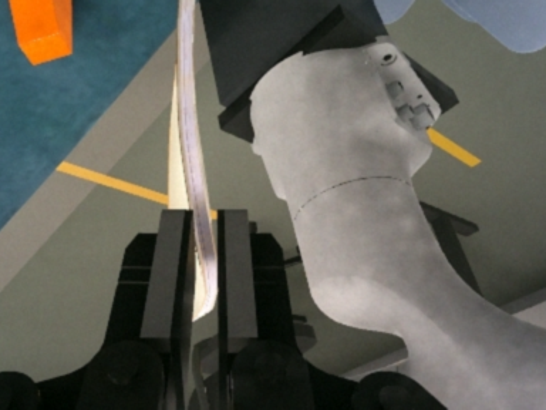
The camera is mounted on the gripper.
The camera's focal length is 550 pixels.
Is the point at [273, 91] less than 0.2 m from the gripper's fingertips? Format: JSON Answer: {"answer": false}
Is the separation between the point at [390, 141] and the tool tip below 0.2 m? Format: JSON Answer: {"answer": false}
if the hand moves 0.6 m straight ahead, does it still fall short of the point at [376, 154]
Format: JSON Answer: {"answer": false}
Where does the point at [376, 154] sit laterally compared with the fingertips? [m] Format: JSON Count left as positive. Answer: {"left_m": -0.132}
